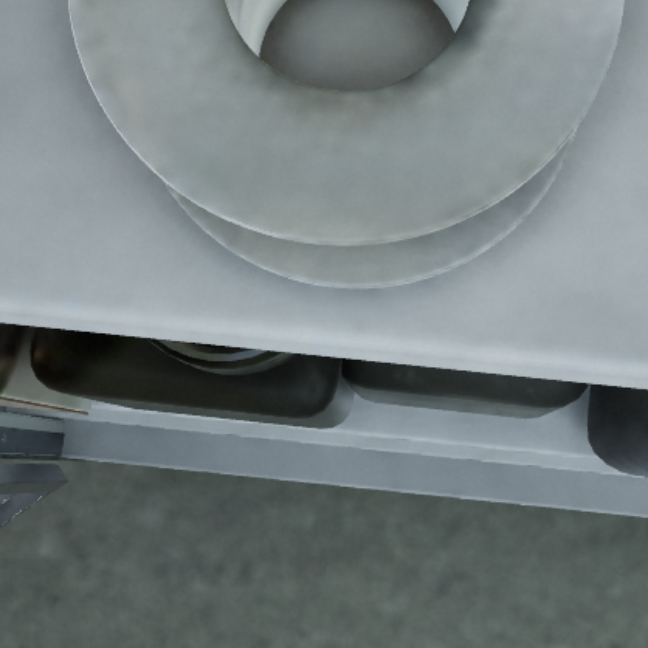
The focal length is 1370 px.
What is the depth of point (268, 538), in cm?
118.0
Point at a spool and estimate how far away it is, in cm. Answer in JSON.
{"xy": [175, 45], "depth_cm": 12.4}
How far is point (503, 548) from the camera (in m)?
1.183
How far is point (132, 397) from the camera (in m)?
0.442
